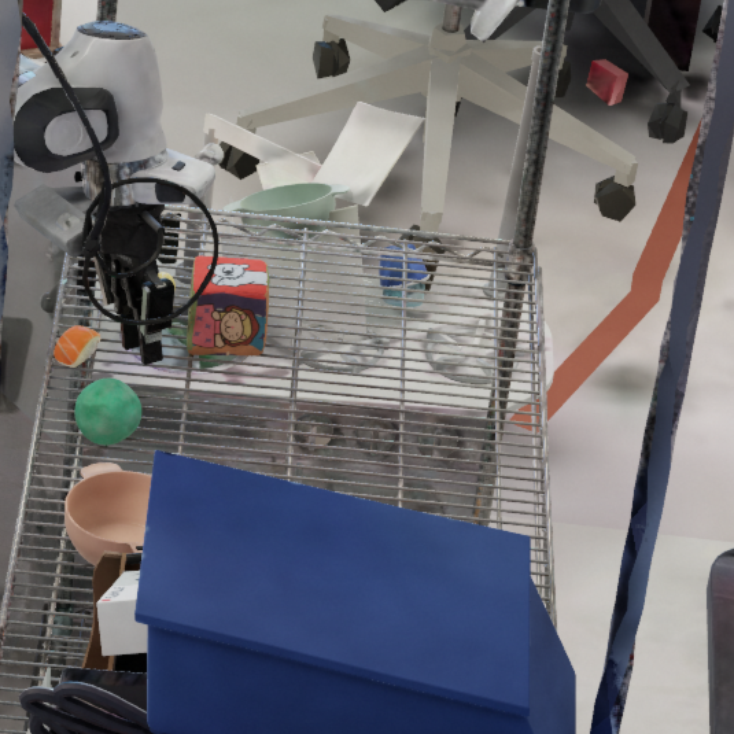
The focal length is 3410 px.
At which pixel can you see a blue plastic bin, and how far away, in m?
(445, 692), 2.515 m

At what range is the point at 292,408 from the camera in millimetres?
3621

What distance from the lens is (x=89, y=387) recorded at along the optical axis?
3.511 metres

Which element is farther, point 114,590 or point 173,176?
point 173,176

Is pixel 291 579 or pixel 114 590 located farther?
pixel 114 590

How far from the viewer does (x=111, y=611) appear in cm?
286.1

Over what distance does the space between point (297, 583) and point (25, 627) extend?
1.800m

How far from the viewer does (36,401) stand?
4120 mm

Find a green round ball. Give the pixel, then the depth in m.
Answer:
[104, 401], 3.494 m

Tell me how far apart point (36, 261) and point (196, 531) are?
147.0 centimetres

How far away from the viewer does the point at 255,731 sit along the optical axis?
256.5cm

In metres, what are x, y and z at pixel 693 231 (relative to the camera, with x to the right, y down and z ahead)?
(0.227, -0.094, 2.369)

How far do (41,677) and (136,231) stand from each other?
0.494 metres

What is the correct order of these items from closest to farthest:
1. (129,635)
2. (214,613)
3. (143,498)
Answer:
(214,613) < (129,635) < (143,498)

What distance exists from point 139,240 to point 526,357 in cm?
90.3

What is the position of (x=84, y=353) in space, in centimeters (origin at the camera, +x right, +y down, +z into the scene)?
(-30.2, -1.5, 363.9)

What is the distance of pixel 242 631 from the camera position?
2514 millimetres

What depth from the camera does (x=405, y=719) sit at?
2.543 m

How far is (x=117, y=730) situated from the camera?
2698 mm
